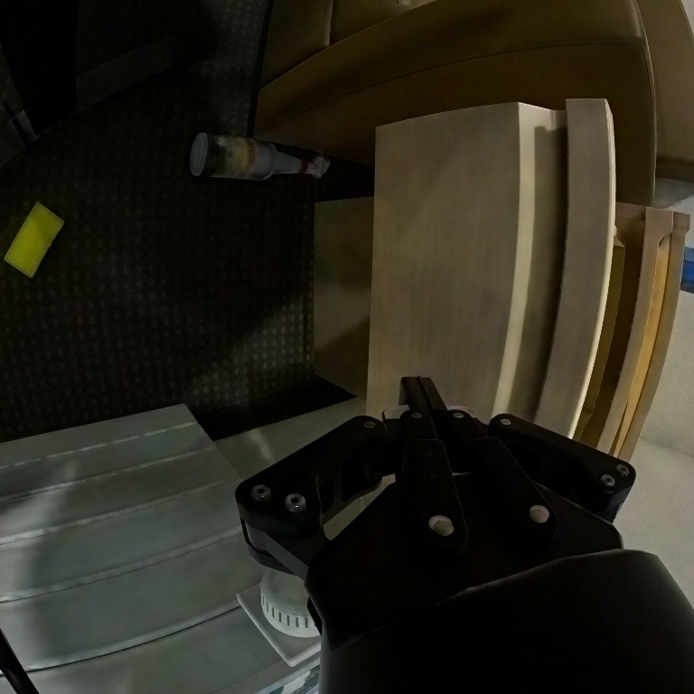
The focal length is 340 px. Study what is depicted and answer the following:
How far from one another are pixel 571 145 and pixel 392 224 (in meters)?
0.111

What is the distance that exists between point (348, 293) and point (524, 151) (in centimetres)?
53.3

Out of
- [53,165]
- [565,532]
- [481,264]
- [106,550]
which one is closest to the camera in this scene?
[565,532]

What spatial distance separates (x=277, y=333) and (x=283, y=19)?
27.12 inches

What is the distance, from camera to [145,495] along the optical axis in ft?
0.995

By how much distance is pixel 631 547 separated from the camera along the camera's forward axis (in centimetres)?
35.2

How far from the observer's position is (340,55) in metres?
0.334

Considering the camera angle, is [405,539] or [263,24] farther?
[263,24]

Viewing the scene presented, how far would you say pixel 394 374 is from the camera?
215mm

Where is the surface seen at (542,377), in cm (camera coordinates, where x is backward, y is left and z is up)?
(-15.3, -9.9, -1.5)

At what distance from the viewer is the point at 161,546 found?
0.245 m

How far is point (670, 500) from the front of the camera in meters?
0.428

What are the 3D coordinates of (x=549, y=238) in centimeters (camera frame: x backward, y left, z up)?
(-13.5, -9.4, 5.1)

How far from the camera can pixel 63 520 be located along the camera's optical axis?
0.234m

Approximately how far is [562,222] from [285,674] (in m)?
0.311

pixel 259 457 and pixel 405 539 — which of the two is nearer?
pixel 405 539

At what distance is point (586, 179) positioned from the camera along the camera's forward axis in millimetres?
106

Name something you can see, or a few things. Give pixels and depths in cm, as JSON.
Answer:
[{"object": "spray bottle", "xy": [203, 151], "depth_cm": 49.7}, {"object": "yellow sponge", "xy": [28, 255], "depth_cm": 38.5}]
